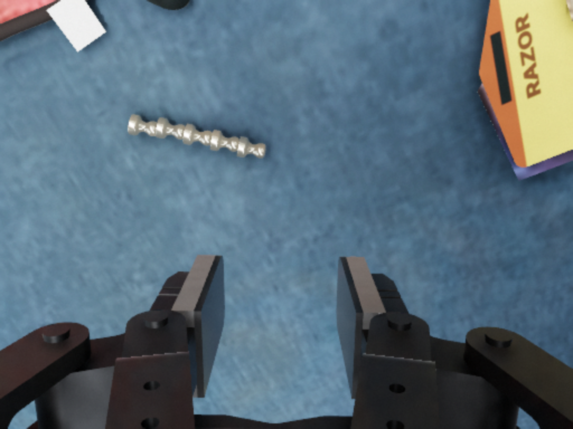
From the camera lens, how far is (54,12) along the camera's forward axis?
1.013ft

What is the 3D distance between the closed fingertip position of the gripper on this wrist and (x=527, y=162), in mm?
215

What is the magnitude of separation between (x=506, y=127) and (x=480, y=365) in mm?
238

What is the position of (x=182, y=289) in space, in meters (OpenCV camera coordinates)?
(-0.024, 0.018, 0.134)

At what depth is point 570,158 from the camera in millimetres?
311

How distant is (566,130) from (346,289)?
0.226 metres

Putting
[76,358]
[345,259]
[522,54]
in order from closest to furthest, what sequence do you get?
[76,358] → [345,259] → [522,54]

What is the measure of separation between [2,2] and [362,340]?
29.5cm

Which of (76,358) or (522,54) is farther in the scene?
(522,54)

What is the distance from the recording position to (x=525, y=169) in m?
0.318

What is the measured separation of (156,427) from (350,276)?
7.4cm

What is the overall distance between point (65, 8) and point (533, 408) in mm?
304

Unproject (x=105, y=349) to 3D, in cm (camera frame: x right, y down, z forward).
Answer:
(-3.7, 2.8, 11.6)

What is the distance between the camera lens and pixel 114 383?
0.285 ft

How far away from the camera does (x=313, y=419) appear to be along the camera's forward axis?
90 millimetres

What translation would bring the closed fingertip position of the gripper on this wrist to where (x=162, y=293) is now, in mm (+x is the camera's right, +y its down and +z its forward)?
(-29, -3, -15)

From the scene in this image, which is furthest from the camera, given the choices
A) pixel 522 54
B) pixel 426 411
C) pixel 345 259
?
pixel 522 54

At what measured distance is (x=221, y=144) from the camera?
12.94 inches

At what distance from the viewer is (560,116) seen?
1.008ft

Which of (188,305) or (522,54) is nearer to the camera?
(188,305)

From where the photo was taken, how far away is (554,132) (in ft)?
1.014

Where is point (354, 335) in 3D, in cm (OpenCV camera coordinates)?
(1.5, 2.7, 12.6)

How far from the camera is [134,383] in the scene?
87mm

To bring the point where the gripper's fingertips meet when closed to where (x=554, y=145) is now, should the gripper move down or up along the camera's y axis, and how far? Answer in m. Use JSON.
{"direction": "up", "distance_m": 0.060}

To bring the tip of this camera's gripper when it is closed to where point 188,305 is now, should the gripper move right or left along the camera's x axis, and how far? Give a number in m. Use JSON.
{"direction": "left", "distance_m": 0.020}

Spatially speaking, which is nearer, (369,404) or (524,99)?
(369,404)

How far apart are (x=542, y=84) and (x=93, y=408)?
0.285 metres
